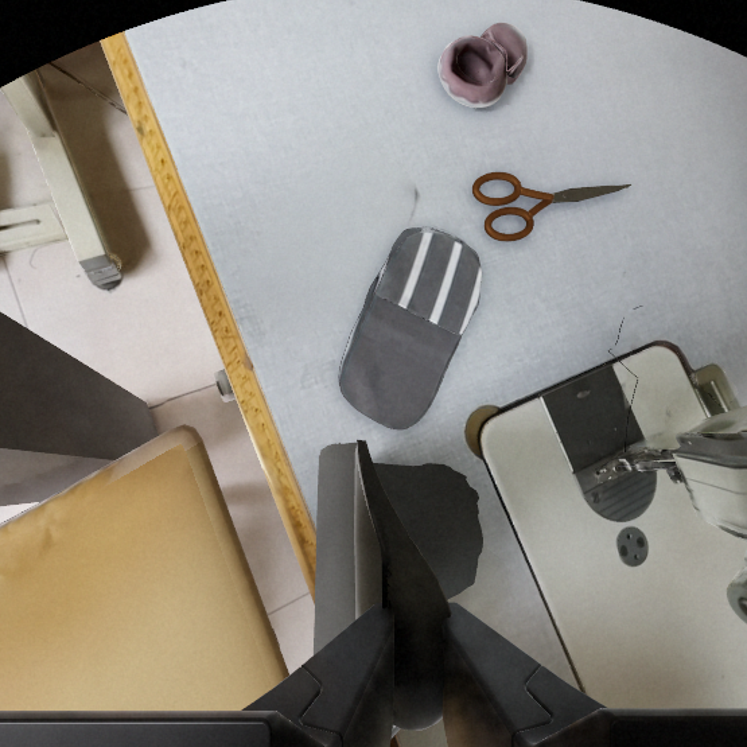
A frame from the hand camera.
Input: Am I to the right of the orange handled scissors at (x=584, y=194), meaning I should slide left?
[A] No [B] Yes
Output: [A] No
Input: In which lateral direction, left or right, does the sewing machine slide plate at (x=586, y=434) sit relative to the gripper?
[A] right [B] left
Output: [A] right
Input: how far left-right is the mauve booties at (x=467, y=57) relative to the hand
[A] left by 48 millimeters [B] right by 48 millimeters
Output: [B] right by 48 millimeters
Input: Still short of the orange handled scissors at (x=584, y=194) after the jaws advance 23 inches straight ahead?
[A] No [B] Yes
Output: [A] No
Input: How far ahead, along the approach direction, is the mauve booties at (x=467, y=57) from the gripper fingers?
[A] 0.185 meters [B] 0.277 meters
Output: [B] 0.277 meters
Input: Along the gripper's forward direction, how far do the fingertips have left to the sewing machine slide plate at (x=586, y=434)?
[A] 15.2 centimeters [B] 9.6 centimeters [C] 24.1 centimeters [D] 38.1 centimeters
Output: [C] 24.1 centimeters
